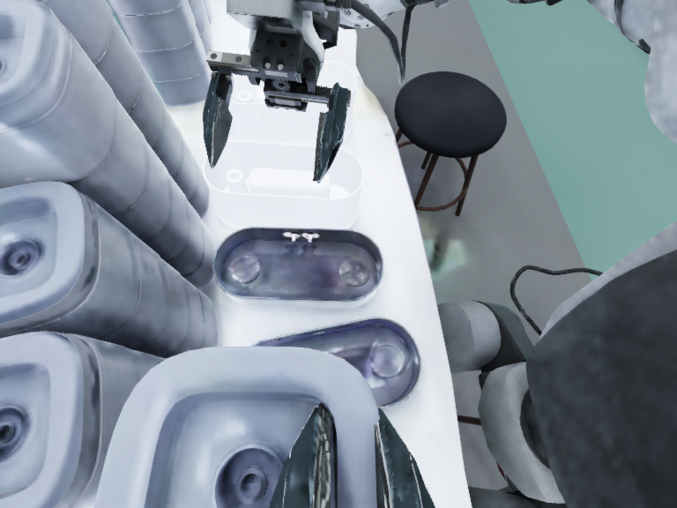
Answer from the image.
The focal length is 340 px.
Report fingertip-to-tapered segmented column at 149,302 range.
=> 173 mm.
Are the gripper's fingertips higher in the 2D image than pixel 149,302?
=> No.
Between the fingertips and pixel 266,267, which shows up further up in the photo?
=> Pixel 266,267.
